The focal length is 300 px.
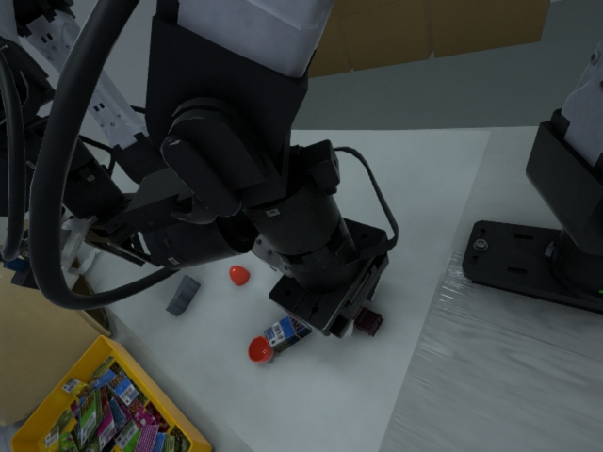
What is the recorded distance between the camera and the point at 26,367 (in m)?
0.433

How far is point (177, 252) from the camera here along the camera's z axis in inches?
7.98

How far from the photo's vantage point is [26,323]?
1.442ft

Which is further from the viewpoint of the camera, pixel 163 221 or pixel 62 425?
pixel 62 425

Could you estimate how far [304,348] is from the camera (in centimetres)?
33.7

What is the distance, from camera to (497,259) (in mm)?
293

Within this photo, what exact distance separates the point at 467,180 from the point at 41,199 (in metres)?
0.427

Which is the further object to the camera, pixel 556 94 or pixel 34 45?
pixel 556 94

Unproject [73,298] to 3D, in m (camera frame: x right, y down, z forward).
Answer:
(-0.123, 0.040, 0.162)

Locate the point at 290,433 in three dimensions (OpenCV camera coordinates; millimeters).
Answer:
(-10, 200, 289)

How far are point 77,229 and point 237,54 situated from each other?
0.329m

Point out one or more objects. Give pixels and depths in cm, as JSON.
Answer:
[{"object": "yellow tray", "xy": [38, 432], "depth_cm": 38.8}, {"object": "pink packet", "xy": [144, 443], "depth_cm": 32.1}, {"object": "blue wrapper", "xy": [122, 391], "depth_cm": 38.2}]

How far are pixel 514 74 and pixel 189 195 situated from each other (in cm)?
207.2

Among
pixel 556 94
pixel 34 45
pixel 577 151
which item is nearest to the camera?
pixel 577 151

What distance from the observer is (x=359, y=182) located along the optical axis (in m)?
0.475

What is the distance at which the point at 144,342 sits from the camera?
439mm

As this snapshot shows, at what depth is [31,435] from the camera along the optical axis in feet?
1.258
